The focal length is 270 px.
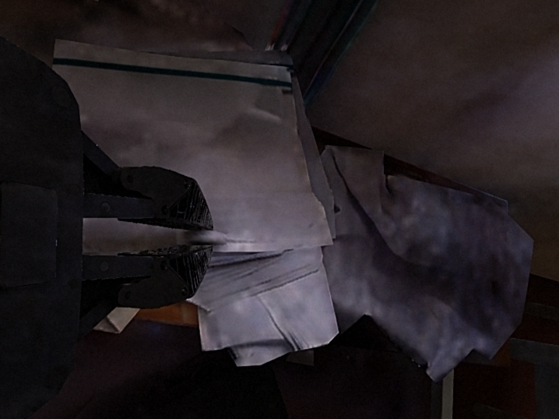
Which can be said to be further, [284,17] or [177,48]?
[177,48]

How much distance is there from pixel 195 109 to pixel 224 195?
3.37 inches

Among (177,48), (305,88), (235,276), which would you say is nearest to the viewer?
(235,276)

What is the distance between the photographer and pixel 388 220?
363mm

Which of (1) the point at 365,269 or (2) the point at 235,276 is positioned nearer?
(2) the point at 235,276

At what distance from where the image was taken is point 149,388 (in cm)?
49.1

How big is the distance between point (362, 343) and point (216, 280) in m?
0.23

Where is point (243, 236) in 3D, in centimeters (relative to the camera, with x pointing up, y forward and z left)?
(-2.3, 21.8, 2.8)

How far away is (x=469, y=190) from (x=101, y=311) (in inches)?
22.77

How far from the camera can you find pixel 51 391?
0.06 m

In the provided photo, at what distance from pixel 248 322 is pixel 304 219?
0.405 ft

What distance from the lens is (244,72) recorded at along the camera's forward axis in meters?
0.28

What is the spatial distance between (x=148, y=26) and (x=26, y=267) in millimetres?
308

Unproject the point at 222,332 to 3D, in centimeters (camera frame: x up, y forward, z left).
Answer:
(-12.7, 26.7, 5.7)

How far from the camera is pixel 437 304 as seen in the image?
37.1 centimetres

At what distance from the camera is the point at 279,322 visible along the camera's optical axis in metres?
0.28

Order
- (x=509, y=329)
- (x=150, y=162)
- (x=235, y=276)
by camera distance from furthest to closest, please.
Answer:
(x=509, y=329), (x=235, y=276), (x=150, y=162)

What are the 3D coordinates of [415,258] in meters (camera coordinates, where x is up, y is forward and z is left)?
(-0.072, 0.371, -0.197)

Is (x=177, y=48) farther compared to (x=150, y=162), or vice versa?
(x=177, y=48)

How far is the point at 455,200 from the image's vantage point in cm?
43.6

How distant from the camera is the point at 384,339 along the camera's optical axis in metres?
0.36

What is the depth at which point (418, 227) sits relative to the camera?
379 mm

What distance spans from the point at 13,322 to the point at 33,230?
0.02m
